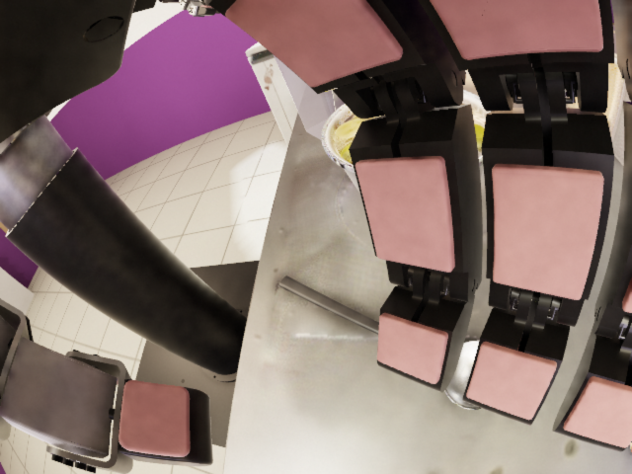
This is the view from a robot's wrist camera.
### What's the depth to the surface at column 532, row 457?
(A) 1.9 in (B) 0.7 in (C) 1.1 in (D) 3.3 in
(D)

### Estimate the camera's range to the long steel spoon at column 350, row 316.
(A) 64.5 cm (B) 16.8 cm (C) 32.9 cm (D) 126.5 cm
(B)

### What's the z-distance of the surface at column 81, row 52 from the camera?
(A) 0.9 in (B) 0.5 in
(A)

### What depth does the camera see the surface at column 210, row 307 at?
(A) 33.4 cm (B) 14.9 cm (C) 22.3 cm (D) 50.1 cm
(D)

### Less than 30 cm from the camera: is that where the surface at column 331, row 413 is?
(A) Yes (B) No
(A)

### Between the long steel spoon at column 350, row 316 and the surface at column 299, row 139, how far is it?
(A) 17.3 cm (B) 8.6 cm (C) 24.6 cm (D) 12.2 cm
(C)

